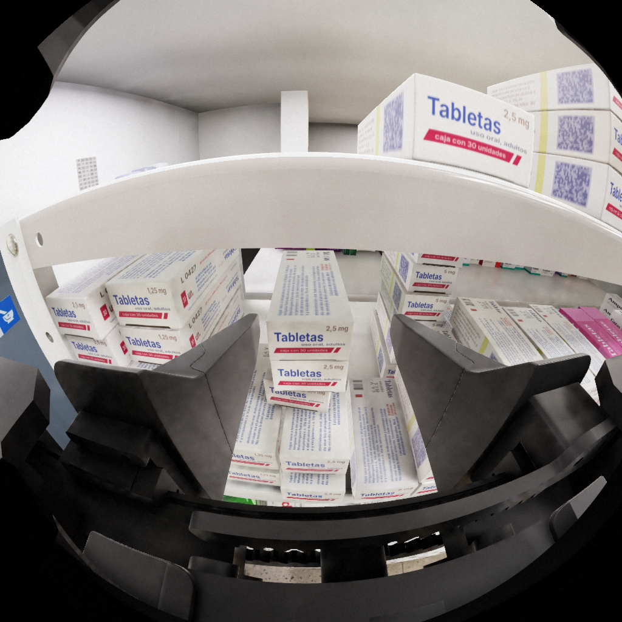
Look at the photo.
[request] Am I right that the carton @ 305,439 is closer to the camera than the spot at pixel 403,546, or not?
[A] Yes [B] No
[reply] [B] No
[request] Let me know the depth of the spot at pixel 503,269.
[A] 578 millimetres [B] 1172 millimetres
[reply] [A] 578 millimetres
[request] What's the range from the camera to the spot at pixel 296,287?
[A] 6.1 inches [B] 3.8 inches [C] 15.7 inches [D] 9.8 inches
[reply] [A] 6.1 inches
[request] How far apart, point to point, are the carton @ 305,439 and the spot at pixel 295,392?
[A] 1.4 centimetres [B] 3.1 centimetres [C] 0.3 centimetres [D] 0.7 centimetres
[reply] [B] 3.1 centimetres
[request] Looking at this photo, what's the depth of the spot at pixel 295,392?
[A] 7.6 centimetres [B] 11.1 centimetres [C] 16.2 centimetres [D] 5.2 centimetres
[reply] [C] 16.2 centimetres
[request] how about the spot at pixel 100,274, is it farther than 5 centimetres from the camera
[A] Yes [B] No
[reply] [A] Yes
